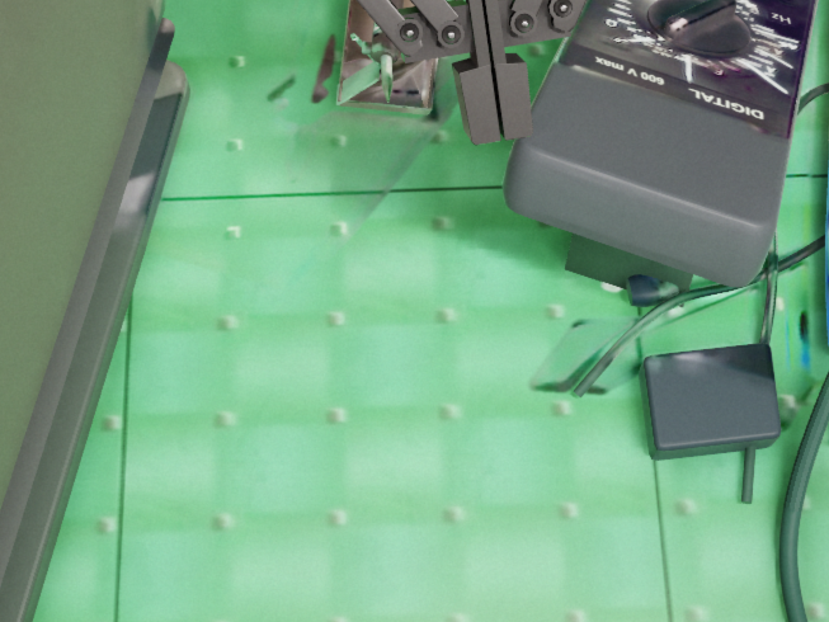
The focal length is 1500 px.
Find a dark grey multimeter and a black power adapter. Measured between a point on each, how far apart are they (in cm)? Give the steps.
Dark grey multimeter: at (645, 158), depth ≈ 45.0 cm
Black power adapter: at (728, 390), depth ≈ 52.3 cm
Gap in the image plane ≈ 9.2 cm
Depth gap = 52.3 - 45.0 = 7.3 cm
Straight-line distance = √(gap in the image plane² + depth gap²) = √(9.2² + 7.3²) = 11.7 cm
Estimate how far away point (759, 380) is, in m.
0.524
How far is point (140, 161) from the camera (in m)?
0.567
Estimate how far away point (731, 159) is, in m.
0.458
